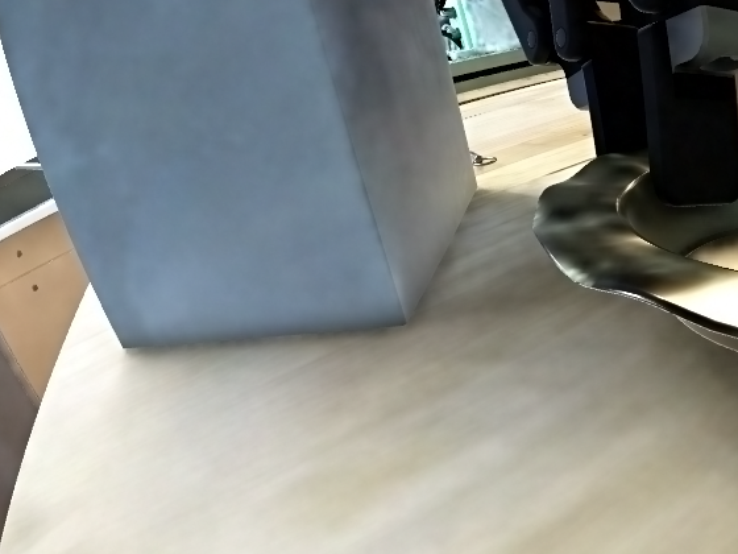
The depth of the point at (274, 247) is 135 millimeters.
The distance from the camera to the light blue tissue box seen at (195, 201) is 137 millimeters.
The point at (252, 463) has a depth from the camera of 100 millimeters.
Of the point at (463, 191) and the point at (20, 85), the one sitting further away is the point at (463, 191).
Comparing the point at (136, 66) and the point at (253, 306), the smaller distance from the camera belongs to the point at (136, 66).
